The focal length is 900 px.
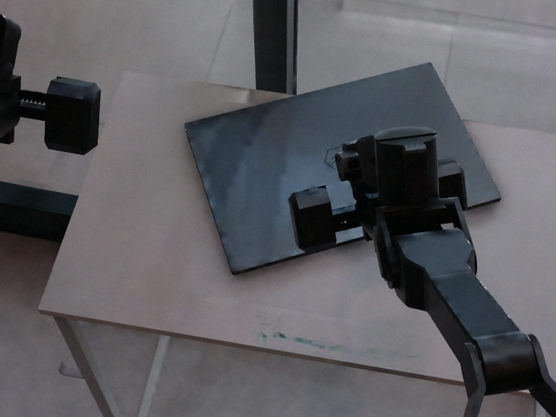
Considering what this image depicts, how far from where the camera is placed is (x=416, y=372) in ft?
3.58

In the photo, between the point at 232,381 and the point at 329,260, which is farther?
the point at 232,381

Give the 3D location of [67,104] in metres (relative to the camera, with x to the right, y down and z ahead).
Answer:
(-0.180, -0.089, 0.774)

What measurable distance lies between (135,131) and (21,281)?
0.83 metres

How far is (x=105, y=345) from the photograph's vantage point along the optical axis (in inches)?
75.10

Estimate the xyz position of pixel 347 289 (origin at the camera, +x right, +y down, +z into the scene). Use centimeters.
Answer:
(8.9, 10.4, 115.2)

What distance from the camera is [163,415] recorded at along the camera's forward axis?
182.7cm

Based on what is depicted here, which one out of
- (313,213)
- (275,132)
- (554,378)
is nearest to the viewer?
(313,213)

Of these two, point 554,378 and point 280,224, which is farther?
point 280,224

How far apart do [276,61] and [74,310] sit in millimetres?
483

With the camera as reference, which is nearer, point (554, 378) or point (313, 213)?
point (313, 213)

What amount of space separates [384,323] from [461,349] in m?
0.50

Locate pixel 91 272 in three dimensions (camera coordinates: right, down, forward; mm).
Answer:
(-241, 83, 1167)

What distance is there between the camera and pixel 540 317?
1.13 metres

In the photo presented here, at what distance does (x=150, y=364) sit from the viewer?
74.20 inches

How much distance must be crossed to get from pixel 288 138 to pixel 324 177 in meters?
0.08

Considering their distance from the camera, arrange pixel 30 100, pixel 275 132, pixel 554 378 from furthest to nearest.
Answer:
1. pixel 275 132
2. pixel 554 378
3. pixel 30 100

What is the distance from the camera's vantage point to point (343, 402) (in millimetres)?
1839

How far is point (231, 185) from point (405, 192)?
0.43 meters

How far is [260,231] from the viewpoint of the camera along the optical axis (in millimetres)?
1172

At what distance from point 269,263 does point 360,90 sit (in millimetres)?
307

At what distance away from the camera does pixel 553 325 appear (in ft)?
3.69

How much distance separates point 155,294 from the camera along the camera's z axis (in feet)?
3.77
